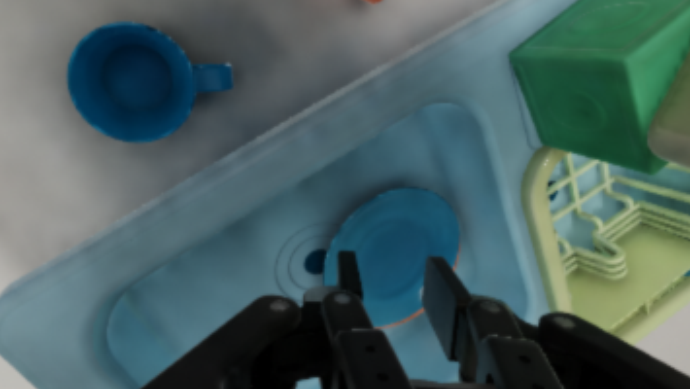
To bring the fingertips to the blue mug seen at column 125, row 59, the gripper must move thirteen centimetres left, nine centimetres up and seven centimetres forward.
With respect to the fingers, the yellow green dish rack seen at column 654, row 286 is located on the right.
The forward offset of the yellow green dish rack seen at column 654, row 286 from the gripper's fingertips along the tool axis is eleven centimetres.
To be aimed dead at the yellow green dish rack seen at column 654, row 286, I should move in my camera view down.
